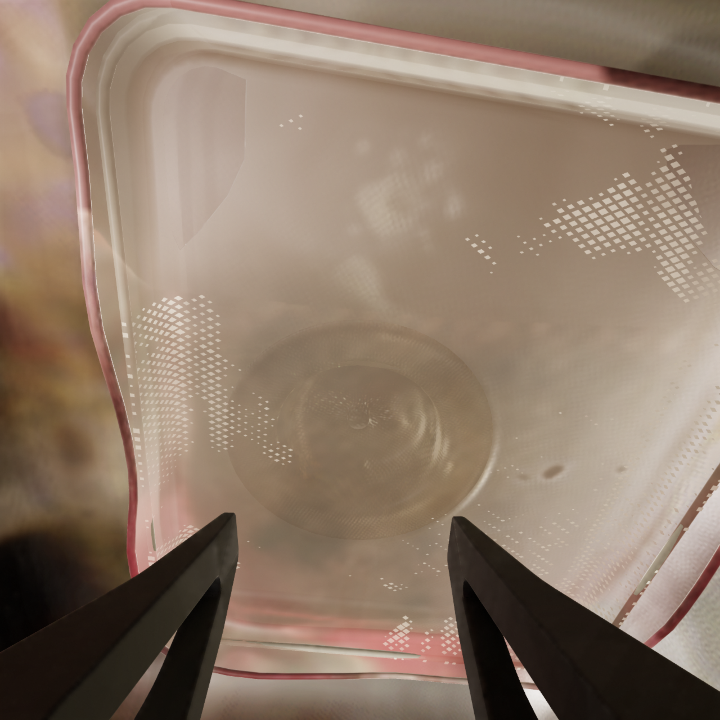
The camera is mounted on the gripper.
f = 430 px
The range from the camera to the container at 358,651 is 0.224 metres.
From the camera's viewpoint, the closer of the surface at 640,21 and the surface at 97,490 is the surface at 640,21.
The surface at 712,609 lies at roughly 0.191 metres from the camera.
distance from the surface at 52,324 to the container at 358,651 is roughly 0.212 metres
